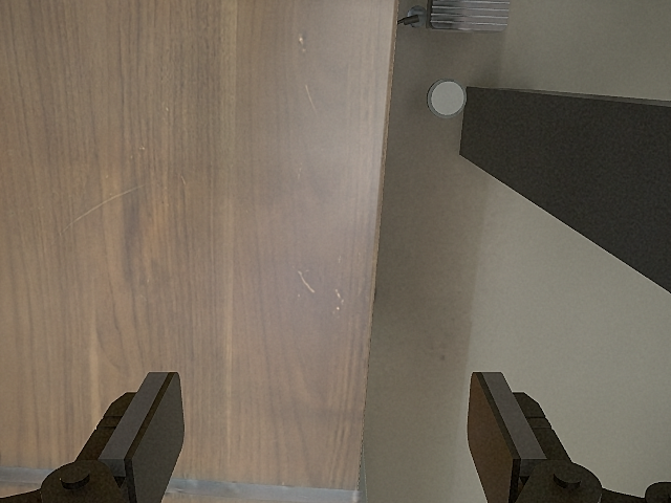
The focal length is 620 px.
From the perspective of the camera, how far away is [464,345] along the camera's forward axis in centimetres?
143.5

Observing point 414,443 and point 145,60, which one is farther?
point 414,443

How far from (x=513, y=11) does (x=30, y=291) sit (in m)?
1.089

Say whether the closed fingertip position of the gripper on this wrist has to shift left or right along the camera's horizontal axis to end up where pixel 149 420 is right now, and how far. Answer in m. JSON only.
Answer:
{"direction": "left", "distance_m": 0.037}

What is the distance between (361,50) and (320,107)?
47 millimetres

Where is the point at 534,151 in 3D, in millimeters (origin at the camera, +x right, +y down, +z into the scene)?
(266, -134, 825)

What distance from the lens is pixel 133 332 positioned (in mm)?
483

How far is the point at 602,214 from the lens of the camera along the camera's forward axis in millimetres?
611

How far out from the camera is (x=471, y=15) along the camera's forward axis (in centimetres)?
88.0

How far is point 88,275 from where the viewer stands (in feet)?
1.541

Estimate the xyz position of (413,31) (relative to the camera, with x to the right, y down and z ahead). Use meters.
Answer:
(0.157, -0.443, 1.244)

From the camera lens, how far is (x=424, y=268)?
1383mm

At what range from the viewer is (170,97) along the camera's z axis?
0.433 metres

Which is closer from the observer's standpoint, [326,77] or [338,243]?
[326,77]

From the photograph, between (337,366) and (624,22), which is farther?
(624,22)

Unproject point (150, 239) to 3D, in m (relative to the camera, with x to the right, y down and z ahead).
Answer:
(-0.139, -0.009, 0.462)

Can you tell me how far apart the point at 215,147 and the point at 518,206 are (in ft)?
3.356

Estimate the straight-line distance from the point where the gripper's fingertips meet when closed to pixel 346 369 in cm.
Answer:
33.6

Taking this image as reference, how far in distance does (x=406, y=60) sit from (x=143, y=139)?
3.014 ft

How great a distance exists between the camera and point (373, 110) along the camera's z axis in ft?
1.429

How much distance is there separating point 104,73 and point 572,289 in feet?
3.975

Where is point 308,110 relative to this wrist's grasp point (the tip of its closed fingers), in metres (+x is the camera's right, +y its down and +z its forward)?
(-0.016, -0.138, 0.275)

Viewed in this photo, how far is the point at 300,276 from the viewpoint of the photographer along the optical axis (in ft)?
1.541

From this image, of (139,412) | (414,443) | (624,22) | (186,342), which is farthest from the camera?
(414,443)

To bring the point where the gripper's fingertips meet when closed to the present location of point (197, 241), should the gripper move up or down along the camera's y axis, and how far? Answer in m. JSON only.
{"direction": "up", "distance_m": 0.046}

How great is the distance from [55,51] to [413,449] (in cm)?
131.0

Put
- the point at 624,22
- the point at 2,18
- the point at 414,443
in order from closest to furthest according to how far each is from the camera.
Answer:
the point at 2,18 → the point at 624,22 → the point at 414,443
